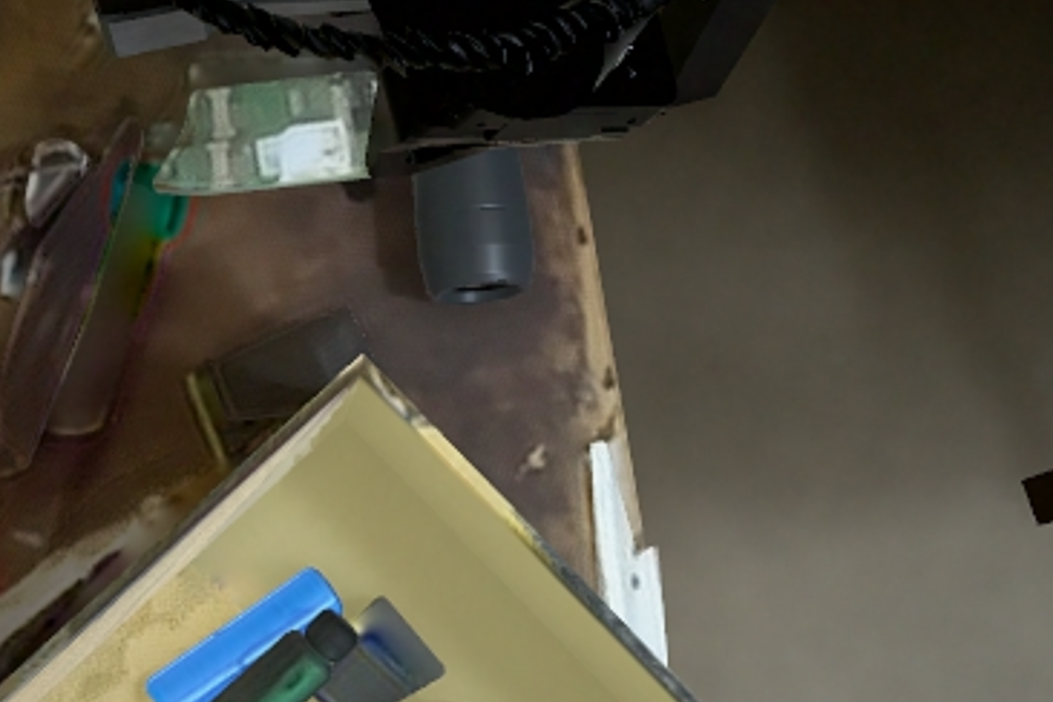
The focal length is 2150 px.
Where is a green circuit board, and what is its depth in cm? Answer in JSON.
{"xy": [317, 142], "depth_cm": 71.3}
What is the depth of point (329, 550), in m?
0.70
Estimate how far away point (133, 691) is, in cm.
68.7
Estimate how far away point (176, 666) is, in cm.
68.0
